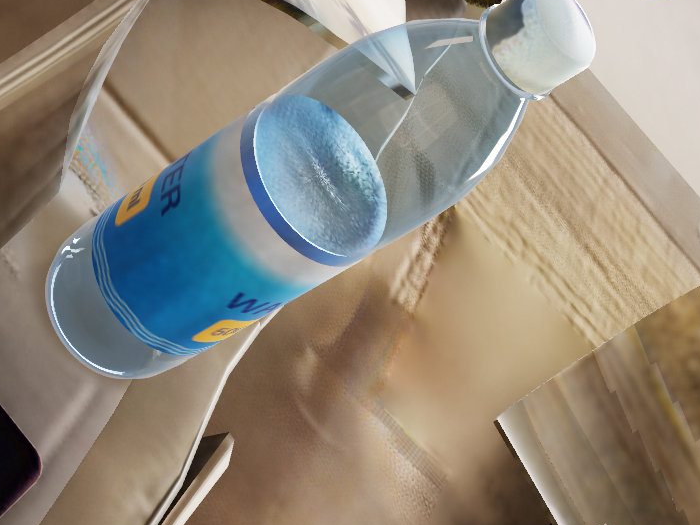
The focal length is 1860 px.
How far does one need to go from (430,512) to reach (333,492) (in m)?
0.063

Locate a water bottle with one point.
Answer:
[229, 237]

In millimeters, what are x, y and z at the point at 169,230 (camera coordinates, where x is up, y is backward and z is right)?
(11, -631, -61)

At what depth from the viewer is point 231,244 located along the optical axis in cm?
61.7

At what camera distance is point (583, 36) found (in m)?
0.566

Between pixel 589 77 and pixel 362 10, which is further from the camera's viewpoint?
pixel 589 77

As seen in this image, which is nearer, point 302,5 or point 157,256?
point 302,5

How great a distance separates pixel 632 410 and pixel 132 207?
0.429m

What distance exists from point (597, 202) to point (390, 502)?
310mm

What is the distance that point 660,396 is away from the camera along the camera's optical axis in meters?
1.018

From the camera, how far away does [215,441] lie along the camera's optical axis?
0.737m

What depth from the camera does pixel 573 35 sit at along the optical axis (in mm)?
562

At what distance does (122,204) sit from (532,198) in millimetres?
437

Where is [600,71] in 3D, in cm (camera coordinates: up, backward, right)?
(24.1, -234.5, 31.6)

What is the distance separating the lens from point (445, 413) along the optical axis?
3.013ft

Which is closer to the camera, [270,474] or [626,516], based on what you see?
[270,474]

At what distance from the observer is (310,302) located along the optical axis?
88.2 centimetres

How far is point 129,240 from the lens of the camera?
64.5 cm
